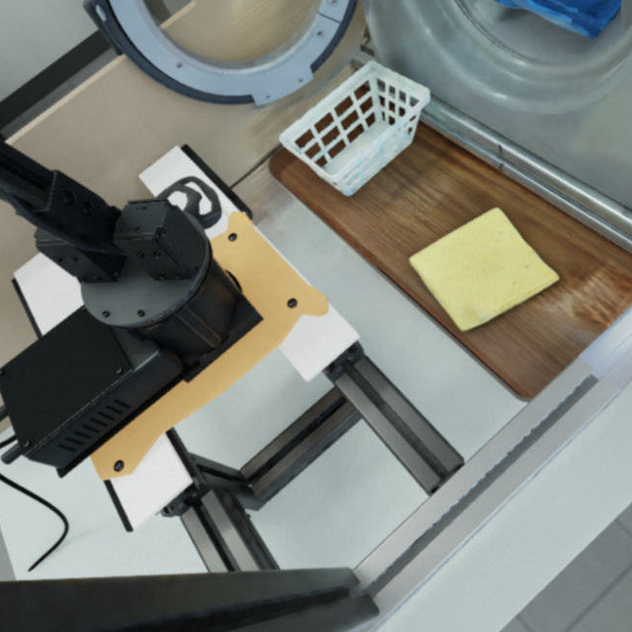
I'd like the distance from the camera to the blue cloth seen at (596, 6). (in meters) Approximately 0.422 meters.
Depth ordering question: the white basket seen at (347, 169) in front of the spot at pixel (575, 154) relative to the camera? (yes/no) No.
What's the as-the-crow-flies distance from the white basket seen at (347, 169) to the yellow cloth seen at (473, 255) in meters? Approximately 0.156 meters.
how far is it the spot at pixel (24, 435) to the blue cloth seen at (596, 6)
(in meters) Approximately 0.581 meters.
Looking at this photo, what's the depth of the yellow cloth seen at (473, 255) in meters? Approximately 0.483 meters.
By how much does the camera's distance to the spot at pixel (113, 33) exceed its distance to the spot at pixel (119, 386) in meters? Approximately 0.090 meters.
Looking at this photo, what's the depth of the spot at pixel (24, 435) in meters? Approximately 0.359 meters.
